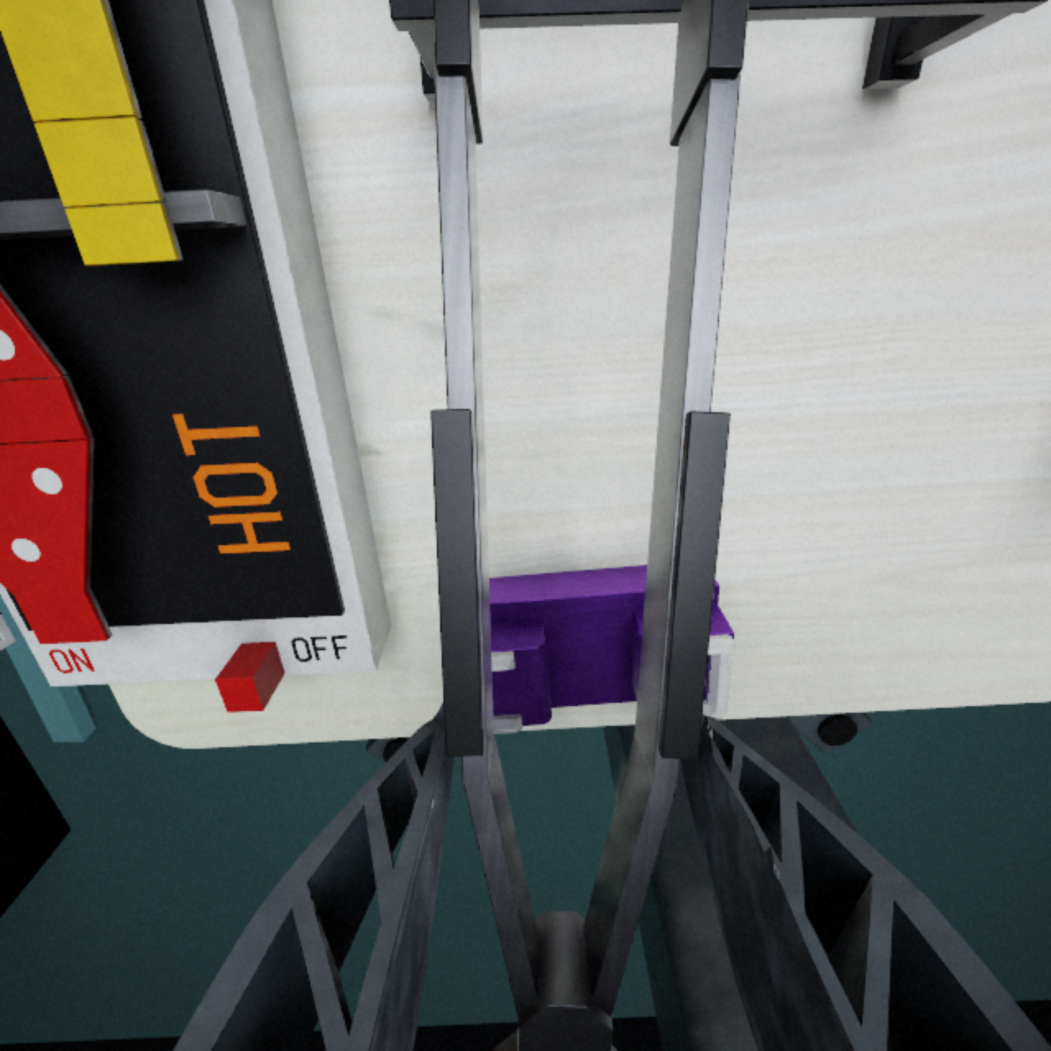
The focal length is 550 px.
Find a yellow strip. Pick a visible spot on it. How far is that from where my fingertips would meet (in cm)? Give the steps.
Where the fingertips would meet: at (565, 666), depth ≈ 9.5 cm
Yellow strip: at (43, 46), depth ≈ 10.2 cm
Forward = object depth − fingertip depth = 10.2 − 9.5 = 0.7 cm
Right of the fingertips ≈ -9.6 cm
Down from the fingertips ≈ -11.3 cm
Total distance = √(forward² + right² + down²) = √(0.7² + (-9.6)² + (-11.3)²) = 14.8 cm
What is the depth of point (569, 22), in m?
0.106
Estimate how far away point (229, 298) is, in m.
0.137
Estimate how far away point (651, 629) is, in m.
0.087
